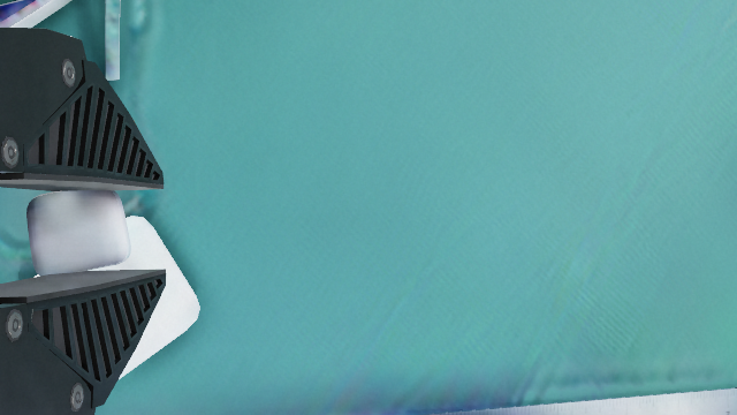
- depth reading for the white eraser at pixel (61, 236): 203 mm
- the spot at pixel (135, 364) depth estimate: 247 mm
- the spot at pixel (43, 379) depth: 149 mm
- camera-to-white strips at pixel (114, 7) distance: 249 mm
